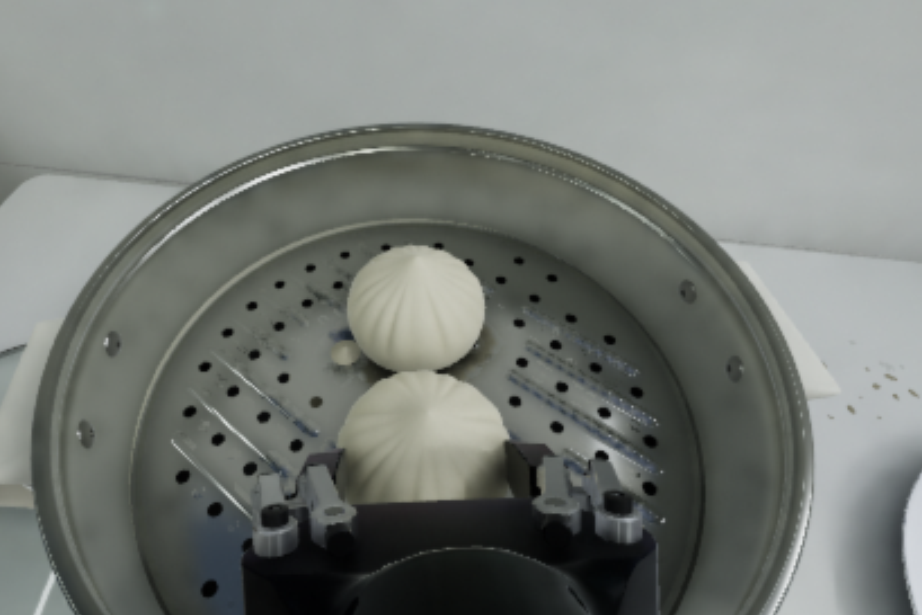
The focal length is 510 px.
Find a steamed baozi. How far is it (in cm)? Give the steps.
Location: (415, 325)
Opposite edges: (347, 308), (484, 308)
Apparent span = 484 - 347 = 137 px
Physical span: about 7.3 cm
Distance = focal length * physical span / apparent span = 510 * 7.3 / 137 = 27.2 cm
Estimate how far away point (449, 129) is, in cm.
29.8
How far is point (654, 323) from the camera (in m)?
0.287
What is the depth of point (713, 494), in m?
0.228
